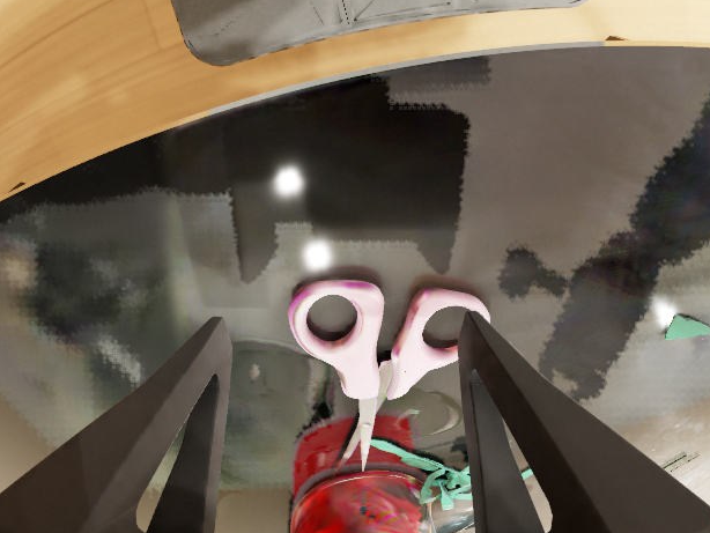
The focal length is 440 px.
The green triangular fabric scrap at x=689, y=326 vs the tangled green fabric strip at x=451, y=479: is the first one farther from the camera? no
Distance from pixel x=211, y=398 to pixel x=253, y=304? Give it in mm. 35 mm
Quick one: pixel x=178, y=6 nearer the lens than pixel x=701, y=154? no
Does the pink handled scissors at x=356, y=377 fall at a range of less than 300 mm from the camera? yes
Who's closer to the camera, pixel x=211, y=398 or pixel x=318, y=323? pixel x=211, y=398
Quick sanity check: pixel x=170, y=506 more than 40 mm out from the camera? yes
